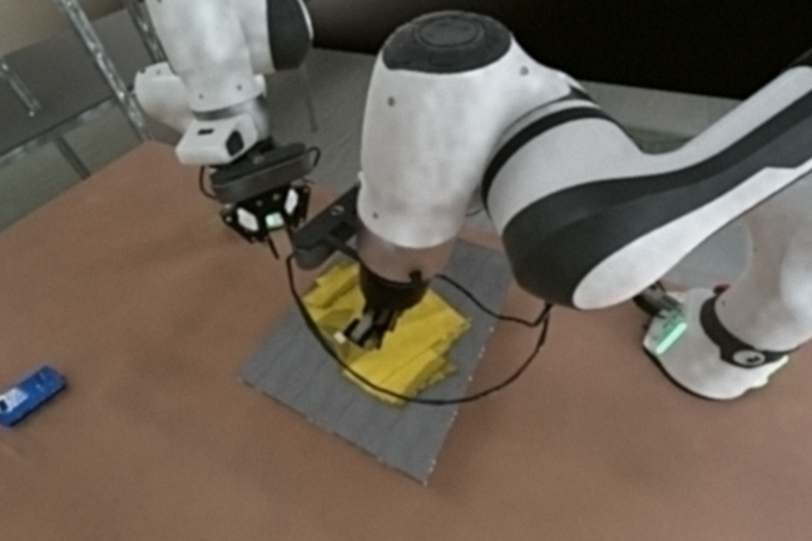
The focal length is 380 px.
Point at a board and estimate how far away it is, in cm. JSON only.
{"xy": [406, 448], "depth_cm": 55.6}
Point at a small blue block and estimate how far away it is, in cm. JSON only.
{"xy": [8, 412], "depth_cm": 69.0}
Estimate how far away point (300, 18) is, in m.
0.473
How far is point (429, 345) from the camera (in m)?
0.648
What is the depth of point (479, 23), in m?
0.209
